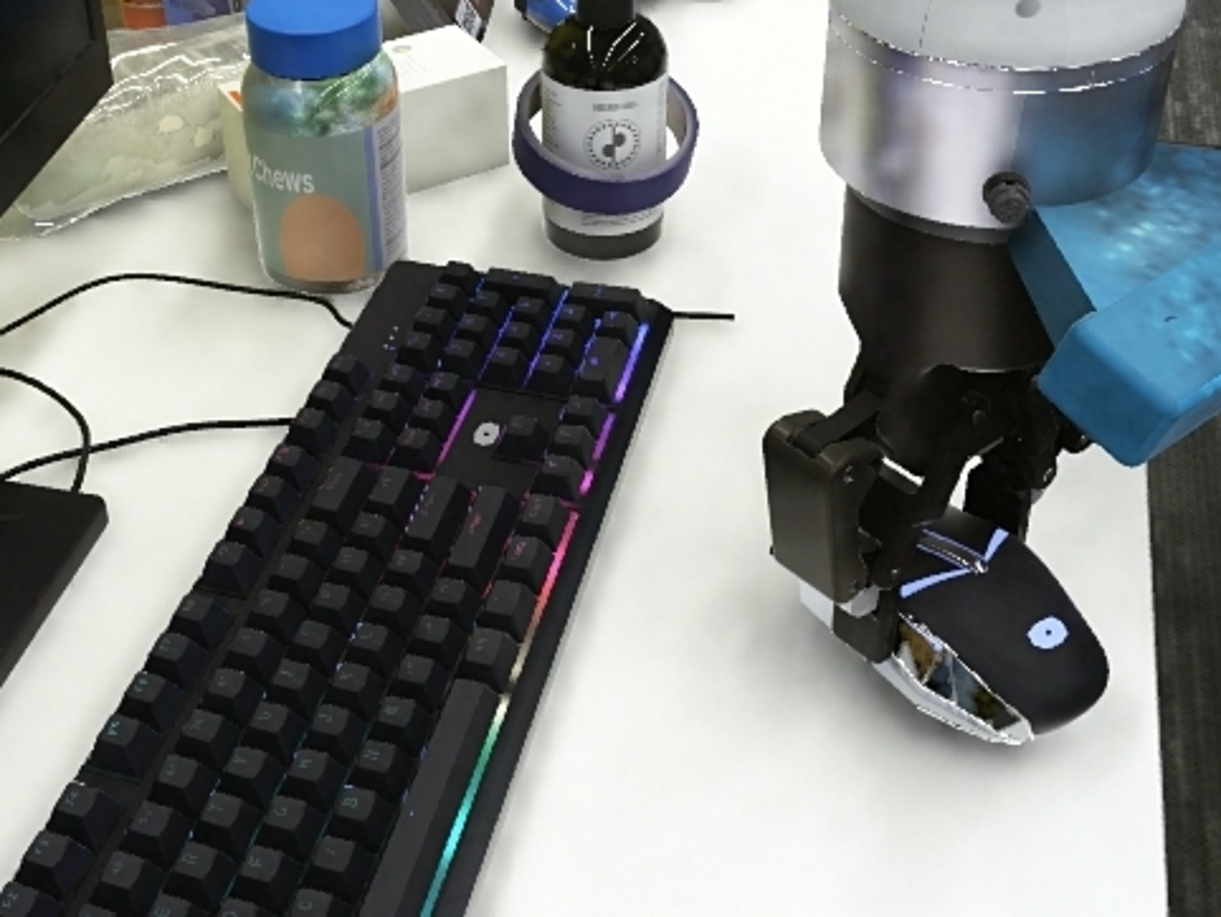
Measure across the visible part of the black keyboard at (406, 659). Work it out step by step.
Actual size ≈ 13.5 cm
Opposite edges: (215, 542), (534, 738)
Apparent size = √((534 - 215)² + (738 - 542)²) = 374 px
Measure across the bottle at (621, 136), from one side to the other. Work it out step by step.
Actual size ≈ 8.5 cm
Opposite edges: (512, 136), (695, 136)
Apparent size = 695 - 512 = 183 px
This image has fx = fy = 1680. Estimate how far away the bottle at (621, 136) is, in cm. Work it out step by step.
Depth = focal length · actual size / apparent size = 1680 · 8.5 / 183 = 78.0 cm
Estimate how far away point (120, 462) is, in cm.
69.9
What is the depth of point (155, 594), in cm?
63.2
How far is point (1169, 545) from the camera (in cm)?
166.8
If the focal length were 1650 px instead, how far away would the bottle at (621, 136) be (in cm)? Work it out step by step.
Depth = focal length · actual size / apparent size = 1650 · 8.5 / 183 = 76.6 cm
